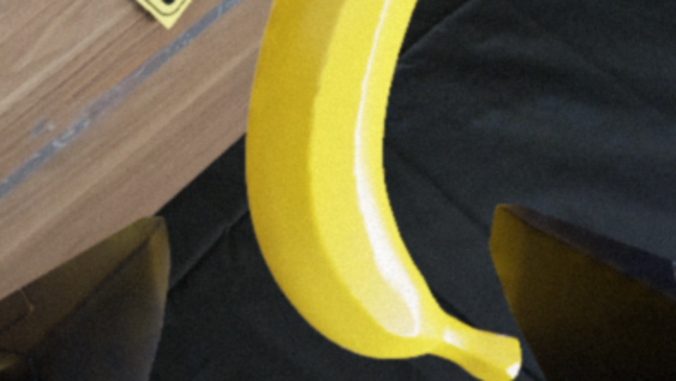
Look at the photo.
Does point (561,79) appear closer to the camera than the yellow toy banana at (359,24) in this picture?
no

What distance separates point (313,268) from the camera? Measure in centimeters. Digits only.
14

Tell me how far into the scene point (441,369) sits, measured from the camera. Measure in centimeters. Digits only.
69

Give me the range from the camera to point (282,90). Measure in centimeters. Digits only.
13

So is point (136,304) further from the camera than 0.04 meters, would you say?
yes

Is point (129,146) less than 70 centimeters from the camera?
yes

